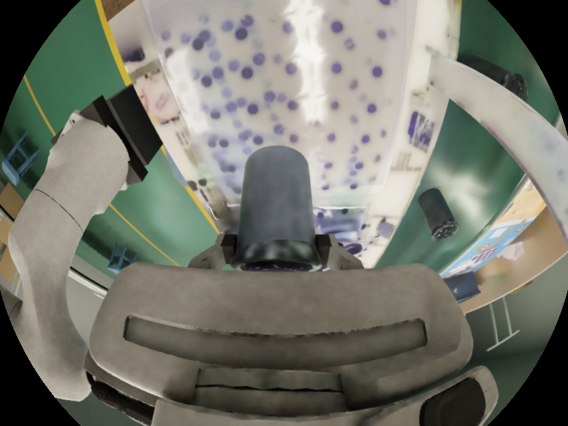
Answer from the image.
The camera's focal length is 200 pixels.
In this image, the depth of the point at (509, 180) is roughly 0.291 meters.
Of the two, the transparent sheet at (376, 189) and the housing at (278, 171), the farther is the transparent sheet.
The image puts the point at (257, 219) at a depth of 0.132 meters.
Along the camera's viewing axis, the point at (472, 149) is 0.256 meters out.
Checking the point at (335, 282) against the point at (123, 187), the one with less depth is the point at (335, 282).
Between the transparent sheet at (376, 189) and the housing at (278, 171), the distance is 0.248 meters.
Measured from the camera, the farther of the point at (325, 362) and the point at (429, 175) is the point at (429, 175).
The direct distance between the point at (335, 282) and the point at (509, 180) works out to 0.616 meters.
